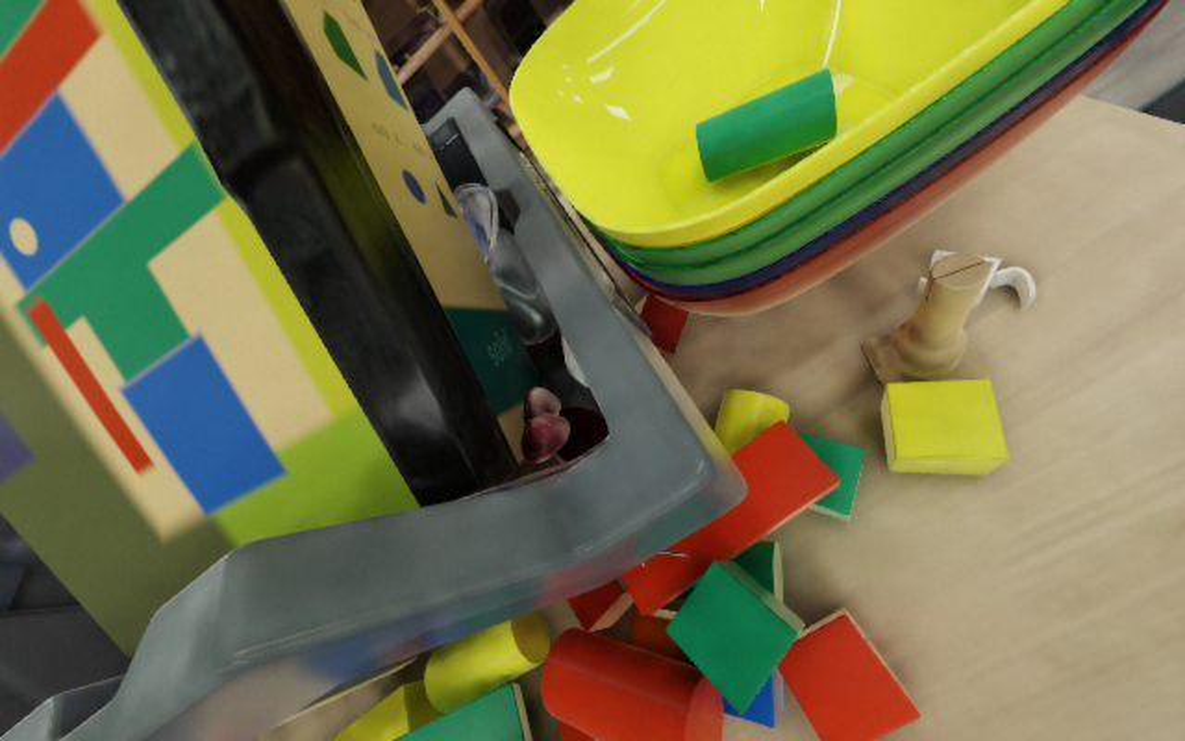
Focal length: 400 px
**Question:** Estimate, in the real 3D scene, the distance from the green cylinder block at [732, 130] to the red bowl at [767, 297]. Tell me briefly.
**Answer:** Just about 3.9 inches.

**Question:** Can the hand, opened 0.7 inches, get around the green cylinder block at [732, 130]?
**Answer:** nope

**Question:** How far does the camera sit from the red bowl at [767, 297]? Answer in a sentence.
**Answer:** The red bowl at [767, 297] sits about 5.8 inches away.

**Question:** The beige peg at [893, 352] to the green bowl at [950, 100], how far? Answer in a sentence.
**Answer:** The distance is about 3.9 inches.

